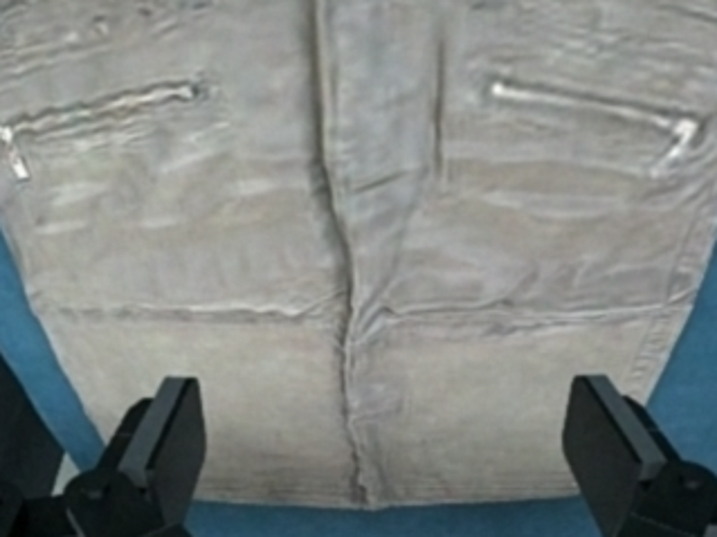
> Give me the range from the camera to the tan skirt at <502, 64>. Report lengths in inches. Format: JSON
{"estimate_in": 10.5}
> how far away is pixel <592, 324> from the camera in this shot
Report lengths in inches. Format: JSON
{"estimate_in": 14.5}
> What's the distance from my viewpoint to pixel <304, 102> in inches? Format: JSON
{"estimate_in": 11.1}
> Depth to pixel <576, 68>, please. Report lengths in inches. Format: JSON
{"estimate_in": 10.5}
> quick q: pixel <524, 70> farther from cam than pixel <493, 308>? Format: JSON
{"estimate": false}
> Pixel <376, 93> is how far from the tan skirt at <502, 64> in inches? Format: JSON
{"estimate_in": 2.3}
